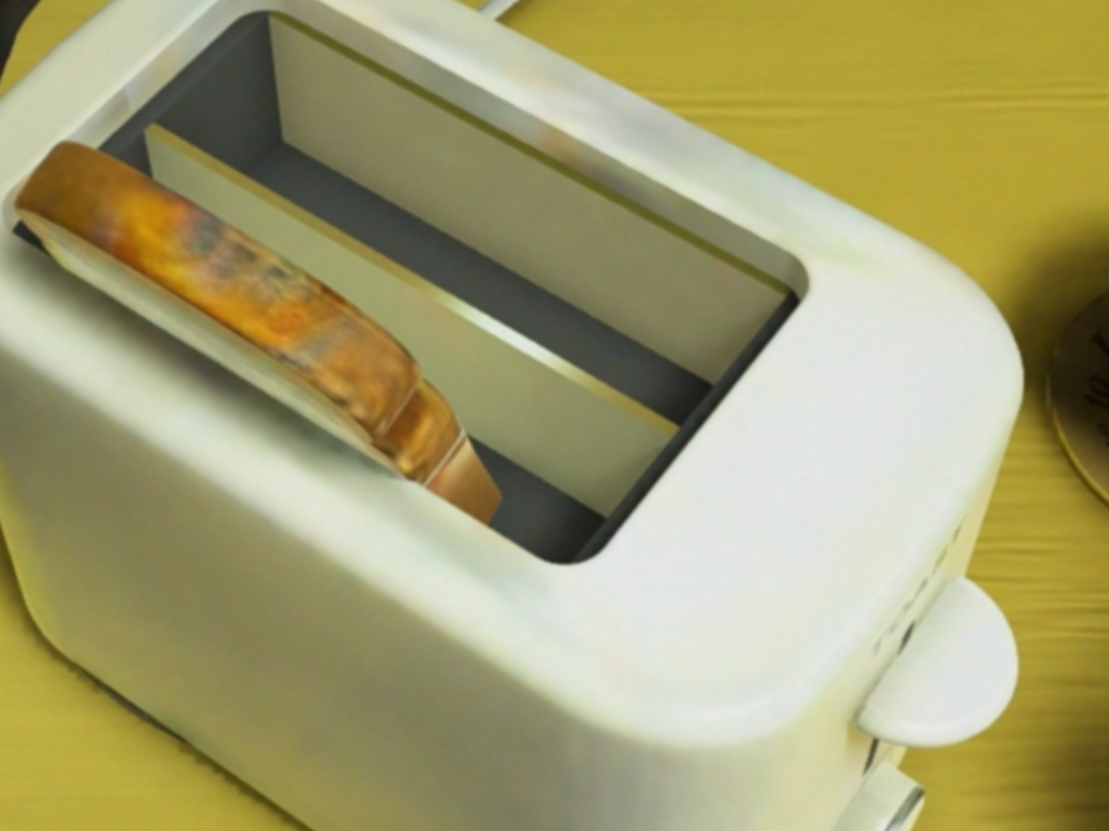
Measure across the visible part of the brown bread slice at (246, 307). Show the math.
Actual span ≈ 9.5 cm
Opposite edges: (32, 174), (472, 447)
Span in the image = √((472 - 32)² + (447 - 174)²) = 518 px
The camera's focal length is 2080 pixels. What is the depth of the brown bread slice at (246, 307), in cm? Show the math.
Distance from the camera = focal length × actual span / span in the image = 2080 × 9.5 / 518 = 38.1 cm
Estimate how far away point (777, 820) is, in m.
0.401
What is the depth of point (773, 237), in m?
0.415
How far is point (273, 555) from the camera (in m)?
0.398
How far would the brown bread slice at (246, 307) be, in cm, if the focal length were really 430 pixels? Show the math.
Distance from the camera = focal length × actual span / span in the image = 430 × 9.5 / 518 = 7.9 cm
